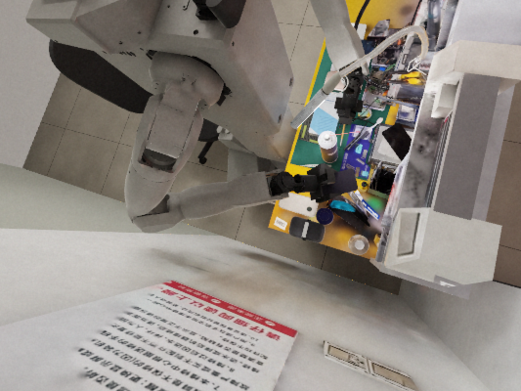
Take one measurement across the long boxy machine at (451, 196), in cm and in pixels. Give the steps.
True span ≈ 53.6 cm
Opposite edges: (436, 283), (478, 42)
Span in pixels = sqrt((478 - 436)^2 + (283 - 42)^2) = 245 px
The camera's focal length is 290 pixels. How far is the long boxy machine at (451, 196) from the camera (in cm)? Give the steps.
Distance from the camera = focal length * true span / span in pixels = 290 * 53.6 / 245 = 63.4 cm
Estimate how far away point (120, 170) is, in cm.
233.8
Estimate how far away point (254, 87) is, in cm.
63.5
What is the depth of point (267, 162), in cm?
163.8
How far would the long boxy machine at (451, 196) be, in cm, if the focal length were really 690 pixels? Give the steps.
Distance from the camera = focal length * true span / span in pixels = 690 * 53.6 / 245 = 151.0 cm
